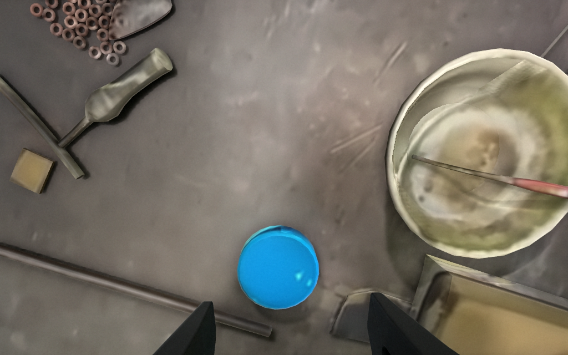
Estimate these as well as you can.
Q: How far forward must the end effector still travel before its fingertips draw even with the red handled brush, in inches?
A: 0.9
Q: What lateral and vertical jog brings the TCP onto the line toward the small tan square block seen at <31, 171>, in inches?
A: left: 3.9, then up: 1.2
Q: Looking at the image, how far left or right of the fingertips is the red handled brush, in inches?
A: right: 3.2
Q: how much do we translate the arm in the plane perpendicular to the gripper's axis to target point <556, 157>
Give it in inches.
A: right: 3.7, then up: 1.5
